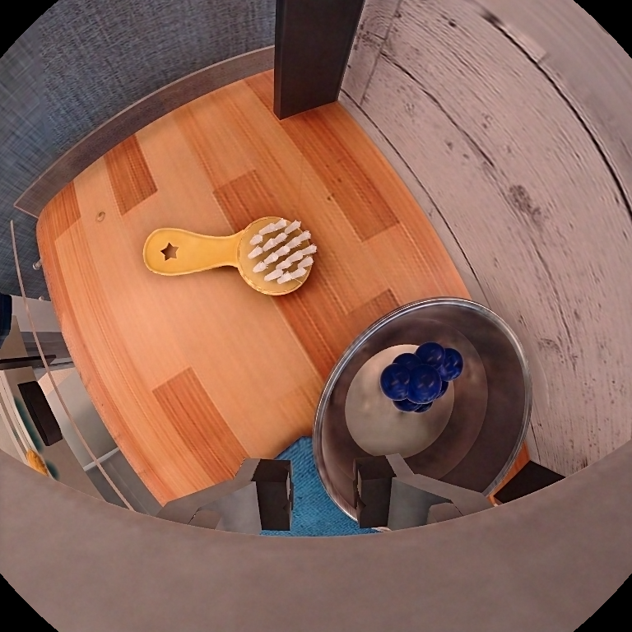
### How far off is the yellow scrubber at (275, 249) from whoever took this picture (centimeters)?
about 13.6 cm

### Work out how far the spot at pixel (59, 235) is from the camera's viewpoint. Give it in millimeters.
about 135 mm

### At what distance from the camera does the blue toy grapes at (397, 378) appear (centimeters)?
about 12.4 cm

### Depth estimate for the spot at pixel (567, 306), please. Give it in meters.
about 0.092 m

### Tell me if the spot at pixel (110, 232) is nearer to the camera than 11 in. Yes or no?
yes

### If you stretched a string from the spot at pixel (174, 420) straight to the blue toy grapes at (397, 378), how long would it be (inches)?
about 4.9 in

